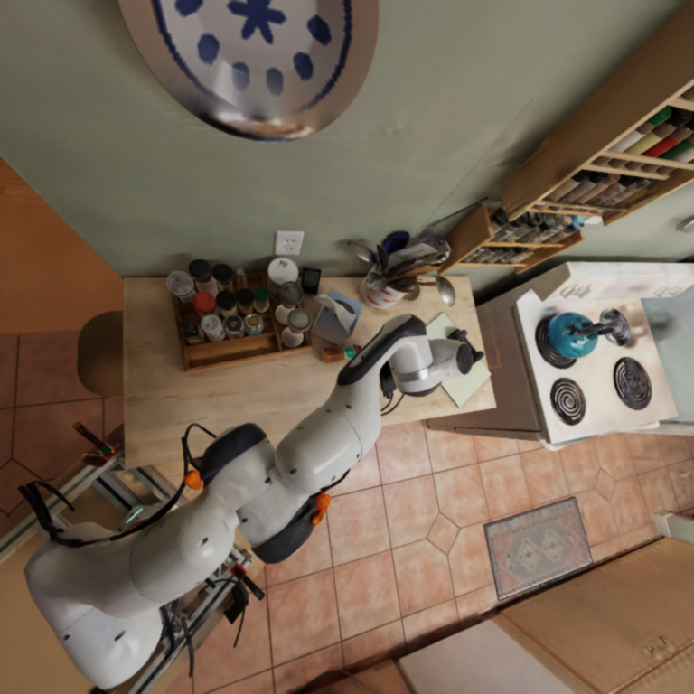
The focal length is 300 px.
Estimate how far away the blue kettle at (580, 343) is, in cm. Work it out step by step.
Physical size: about 16.6 cm
Opposite edges: (578, 358), (586, 317)
Apparent size = sqrt((586 - 578)^2 + (358 - 317)^2) = 42 px
Depth = focal length * physical size / apparent size = 300 * 16.6 / 42 = 118.6 cm
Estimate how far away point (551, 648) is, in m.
1.529
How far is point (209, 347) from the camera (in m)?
0.895
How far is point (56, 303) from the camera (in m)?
1.610
